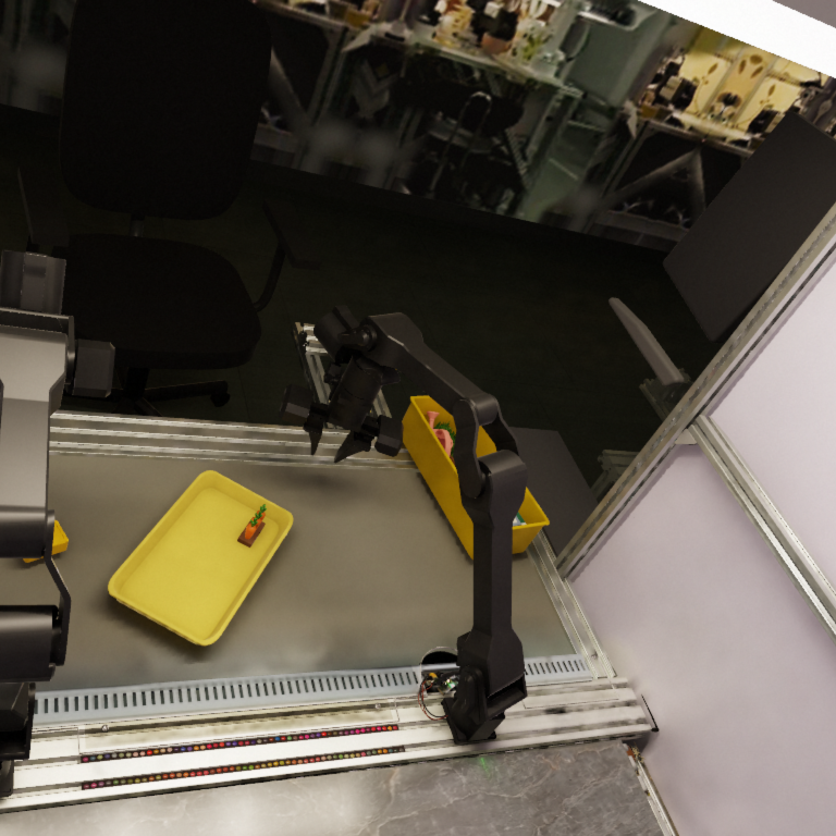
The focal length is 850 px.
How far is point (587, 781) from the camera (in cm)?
117.4
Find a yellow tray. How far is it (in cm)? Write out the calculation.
Location: (199, 592)
Edges: (155, 525), (251, 587)
Span in the image = √((251 - 155)² + (587 - 525)²) = 114 px
Physical span ≈ 16.0 cm
Depth = focal length × physical span / span in the image = 850 × 16.0 / 114 = 119.3 cm
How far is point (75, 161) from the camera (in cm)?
199.1
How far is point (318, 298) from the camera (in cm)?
321.8
